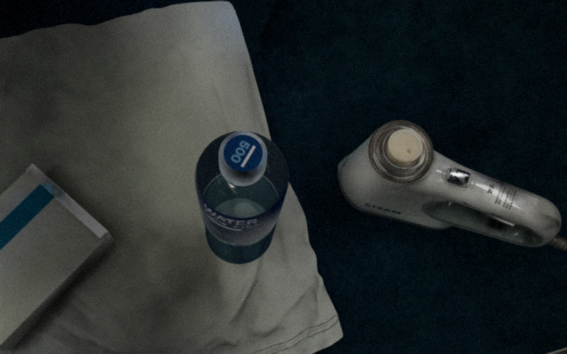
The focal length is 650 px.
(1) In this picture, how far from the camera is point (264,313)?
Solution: It's 61 centimetres away.
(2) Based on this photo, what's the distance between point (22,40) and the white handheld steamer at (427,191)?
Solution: Roughly 44 centimetres in a straight line.
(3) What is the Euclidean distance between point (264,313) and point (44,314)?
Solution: Around 20 centimetres, point to point.
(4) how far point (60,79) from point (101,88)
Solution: Straight line: 4 centimetres.
